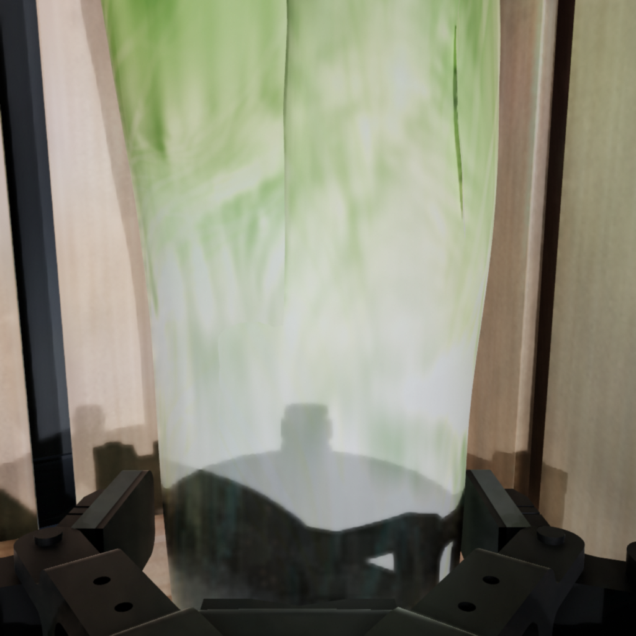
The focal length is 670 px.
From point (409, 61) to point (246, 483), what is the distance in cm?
9.2

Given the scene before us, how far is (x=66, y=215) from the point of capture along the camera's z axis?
21.0 centimetres

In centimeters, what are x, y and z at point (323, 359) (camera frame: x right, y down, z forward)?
(0.1, 0.8, 12.7)

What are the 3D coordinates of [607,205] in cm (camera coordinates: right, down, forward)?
(7.2, -2.8, 16.6)

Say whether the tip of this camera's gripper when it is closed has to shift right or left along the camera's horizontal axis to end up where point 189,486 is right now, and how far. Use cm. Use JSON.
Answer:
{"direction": "left", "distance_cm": 2.5}

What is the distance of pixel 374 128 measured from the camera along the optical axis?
132 millimetres

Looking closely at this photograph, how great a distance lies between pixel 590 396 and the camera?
0.176m

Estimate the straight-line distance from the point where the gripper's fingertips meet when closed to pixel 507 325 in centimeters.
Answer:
8.5

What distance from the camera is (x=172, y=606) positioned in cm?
9.3

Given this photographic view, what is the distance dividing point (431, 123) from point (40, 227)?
0.489 ft

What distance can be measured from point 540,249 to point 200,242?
11.4 cm

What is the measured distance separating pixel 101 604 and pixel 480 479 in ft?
0.313

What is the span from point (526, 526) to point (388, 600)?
0.039m

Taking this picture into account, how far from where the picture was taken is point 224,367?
0.132m

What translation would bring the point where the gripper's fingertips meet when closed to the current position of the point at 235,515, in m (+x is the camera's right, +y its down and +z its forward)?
(-0.014, -0.007, -0.037)

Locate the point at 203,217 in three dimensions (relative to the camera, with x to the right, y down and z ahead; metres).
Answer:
(-0.022, -0.019, 0.127)

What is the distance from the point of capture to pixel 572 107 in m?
0.174

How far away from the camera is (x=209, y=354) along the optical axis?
5.25 inches

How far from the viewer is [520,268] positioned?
0.201m

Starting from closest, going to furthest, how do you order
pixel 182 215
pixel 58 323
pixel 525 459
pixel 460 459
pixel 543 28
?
pixel 182 215 → pixel 460 459 → pixel 543 28 → pixel 525 459 → pixel 58 323

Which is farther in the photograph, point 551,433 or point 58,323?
point 58,323

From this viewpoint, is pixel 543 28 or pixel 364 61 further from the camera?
pixel 543 28

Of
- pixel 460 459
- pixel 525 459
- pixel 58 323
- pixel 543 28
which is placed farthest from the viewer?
pixel 58 323

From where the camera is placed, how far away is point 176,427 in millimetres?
144

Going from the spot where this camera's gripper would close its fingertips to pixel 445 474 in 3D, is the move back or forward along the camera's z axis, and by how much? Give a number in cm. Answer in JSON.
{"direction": "back", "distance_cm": 3.0}

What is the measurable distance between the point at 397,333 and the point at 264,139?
4.5 centimetres
